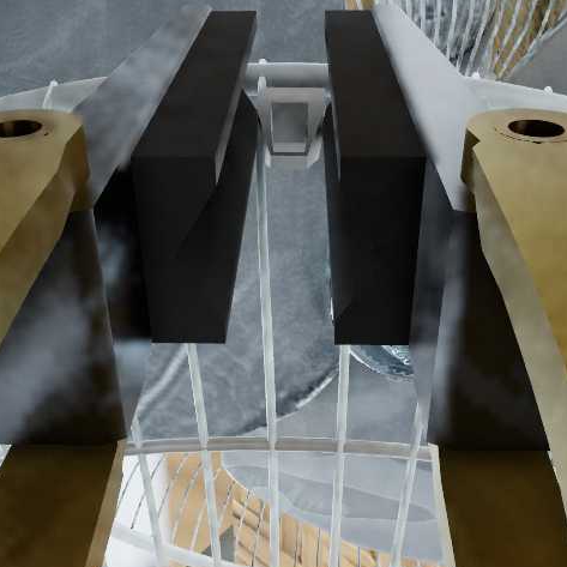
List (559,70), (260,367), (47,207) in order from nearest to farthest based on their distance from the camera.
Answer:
(47,207) → (559,70) → (260,367)

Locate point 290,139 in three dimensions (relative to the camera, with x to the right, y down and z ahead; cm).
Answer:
(0.1, -2.3, 12.2)

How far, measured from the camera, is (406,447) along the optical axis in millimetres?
123

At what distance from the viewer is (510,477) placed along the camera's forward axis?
0.062 metres

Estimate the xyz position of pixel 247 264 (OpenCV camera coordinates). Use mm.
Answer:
(-15, -8, 317)

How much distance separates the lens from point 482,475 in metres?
0.063

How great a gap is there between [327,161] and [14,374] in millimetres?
63

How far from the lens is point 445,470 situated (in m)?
0.063

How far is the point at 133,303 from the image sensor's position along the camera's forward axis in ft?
0.225

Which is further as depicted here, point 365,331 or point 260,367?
point 260,367

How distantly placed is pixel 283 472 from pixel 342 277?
372 mm

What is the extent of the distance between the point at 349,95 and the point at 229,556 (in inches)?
80.20

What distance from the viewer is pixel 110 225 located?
0.060 metres

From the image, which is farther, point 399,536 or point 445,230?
point 399,536

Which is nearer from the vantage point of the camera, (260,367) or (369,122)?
(369,122)

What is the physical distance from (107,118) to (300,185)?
23.2 centimetres

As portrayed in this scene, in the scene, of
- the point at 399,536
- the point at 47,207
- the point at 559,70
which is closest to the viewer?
the point at 47,207

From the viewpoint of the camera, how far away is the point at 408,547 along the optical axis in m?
0.462

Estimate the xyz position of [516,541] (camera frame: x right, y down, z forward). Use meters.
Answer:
(0.017, 0.019, 0.057)

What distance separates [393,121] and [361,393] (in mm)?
325

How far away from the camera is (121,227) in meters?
0.064

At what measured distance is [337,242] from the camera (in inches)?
3.44

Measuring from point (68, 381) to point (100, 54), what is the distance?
0.745 ft
